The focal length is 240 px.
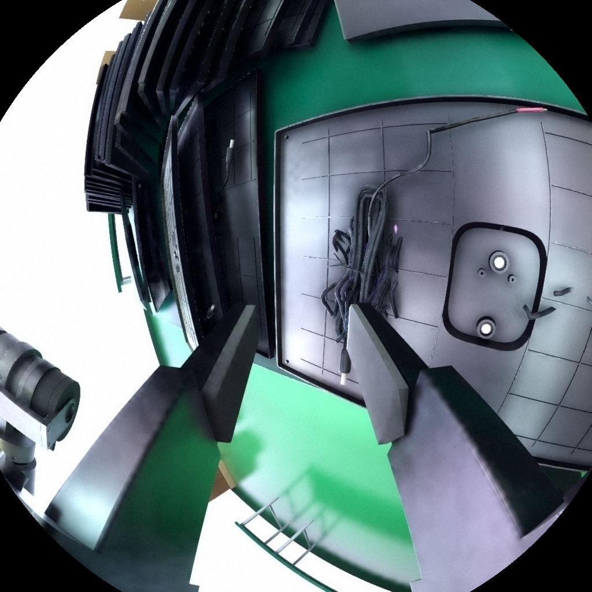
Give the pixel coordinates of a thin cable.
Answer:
[454,125]

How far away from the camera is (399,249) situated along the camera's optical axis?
0.488 feet

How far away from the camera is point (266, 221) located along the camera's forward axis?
0.261m

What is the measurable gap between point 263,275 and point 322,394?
1298 millimetres

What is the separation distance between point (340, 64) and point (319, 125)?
80 millimetres

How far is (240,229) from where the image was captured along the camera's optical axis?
0.927 feet

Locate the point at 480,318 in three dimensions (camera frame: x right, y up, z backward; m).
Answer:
(0.123, -0.015, -0.124)

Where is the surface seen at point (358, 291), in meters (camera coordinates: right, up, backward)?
(0.046, 0.003, -0.171)

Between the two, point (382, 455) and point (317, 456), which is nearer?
point (382, 455)

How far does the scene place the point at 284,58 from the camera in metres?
0.177

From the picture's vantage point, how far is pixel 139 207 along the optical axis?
48.4cm

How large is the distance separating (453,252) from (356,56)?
7.77 inches

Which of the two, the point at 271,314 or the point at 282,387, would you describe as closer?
the point at 271,314

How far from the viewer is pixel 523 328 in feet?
0.339

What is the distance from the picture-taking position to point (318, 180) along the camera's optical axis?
18.0cm

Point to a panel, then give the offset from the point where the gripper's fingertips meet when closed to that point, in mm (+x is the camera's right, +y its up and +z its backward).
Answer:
(180,240), offset (-141, 76, -179)

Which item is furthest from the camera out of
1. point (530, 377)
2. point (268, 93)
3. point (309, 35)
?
point (268, 93)

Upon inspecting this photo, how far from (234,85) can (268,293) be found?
0.290 metres

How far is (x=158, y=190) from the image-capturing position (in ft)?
1.630
